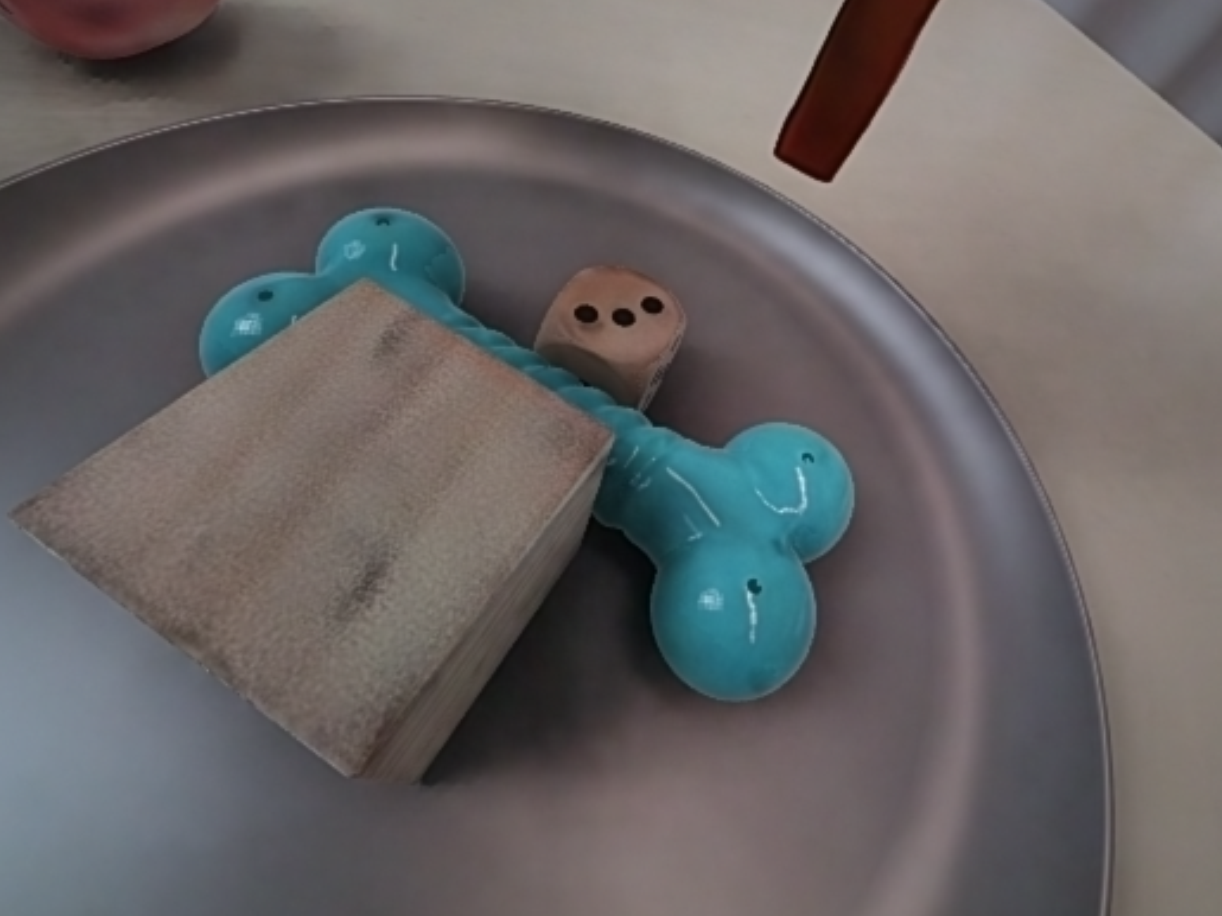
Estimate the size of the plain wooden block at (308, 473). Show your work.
True span ≈ 5.7 cm
Edge pixels: (194, 388), (520, 633)
Span in pixels = √((520 − 194)² + (633 − 388)²) = 408 px
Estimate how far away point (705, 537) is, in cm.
10.1
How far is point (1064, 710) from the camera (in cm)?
11.4
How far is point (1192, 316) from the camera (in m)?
0.244
